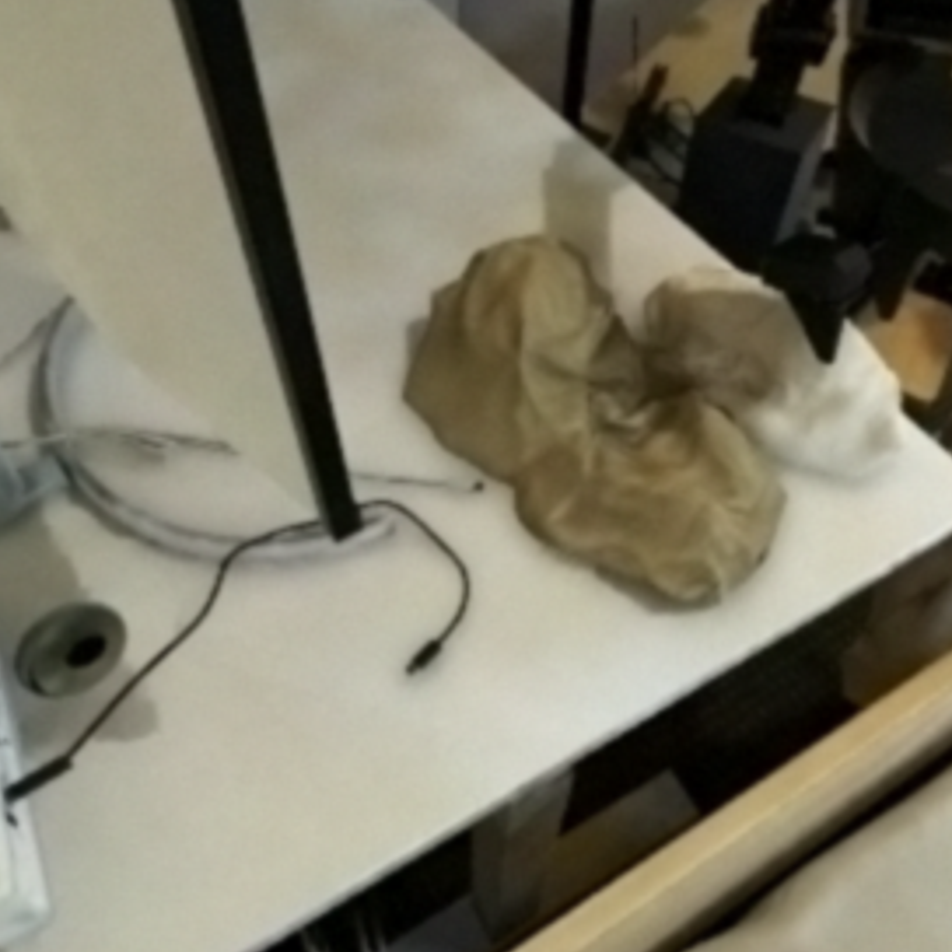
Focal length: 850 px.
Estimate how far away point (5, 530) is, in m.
0.611
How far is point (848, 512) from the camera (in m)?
0.661
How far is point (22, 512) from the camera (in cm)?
62.1
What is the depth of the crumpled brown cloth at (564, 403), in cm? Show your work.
True size ≈ 34.2 cm
Edge pixels: (448, 283), (741, 587)
Size in pixels = √((741 − 448)² + (587 − 283)²) = 422 px
Distance = focal length × true size ÷ size in pixels = 850 × 34.2 ÷ 422 = 68.9 cm
